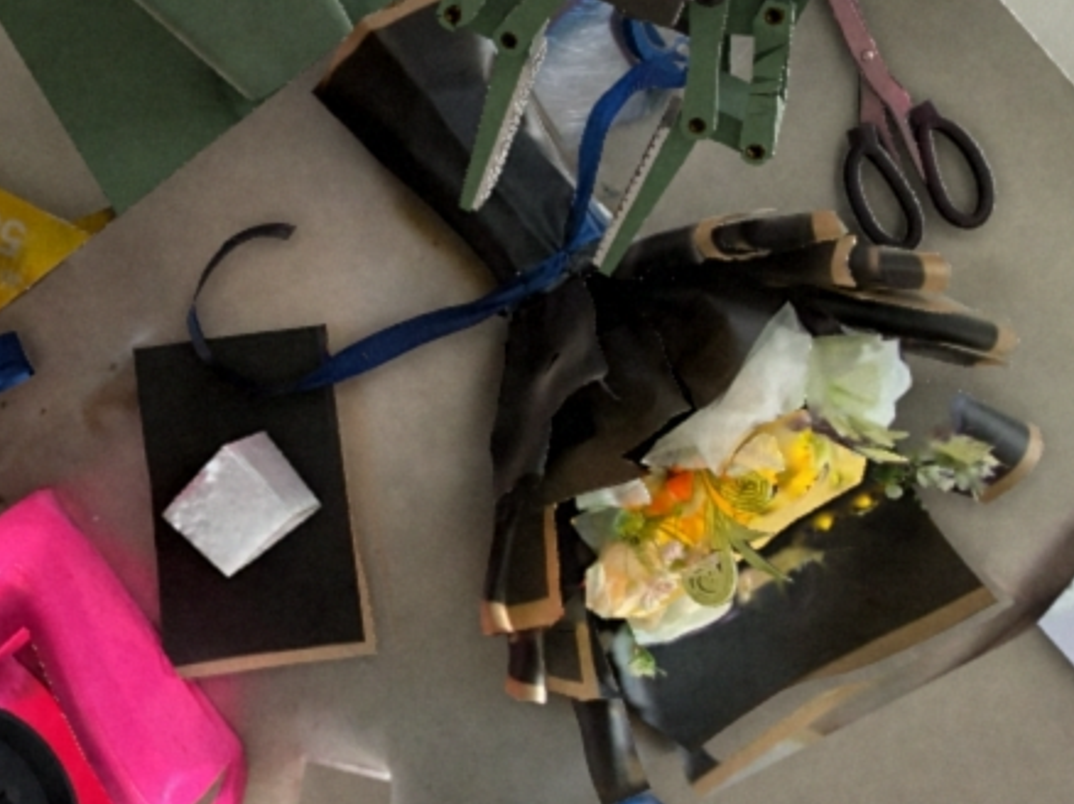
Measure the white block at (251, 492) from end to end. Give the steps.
True size ≈ 6.8 cm
Edges: (190, 541), (289, 463)
Apparent size = √((289 − 190)² + (541 − 463)²) = 126 px
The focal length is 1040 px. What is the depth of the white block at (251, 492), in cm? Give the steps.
Distance = focal length × true size ÷ apparent size = 1040 × 6.8 ÷ 126 = 56.1 cm
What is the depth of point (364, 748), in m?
0.572
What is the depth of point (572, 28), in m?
0.592
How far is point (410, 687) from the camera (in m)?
0.572
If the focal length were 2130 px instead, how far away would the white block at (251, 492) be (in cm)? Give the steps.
Distance = focal length × true size ÷ apparent size = 2130 × 6.8 ÷ 126 = 115.0 cm
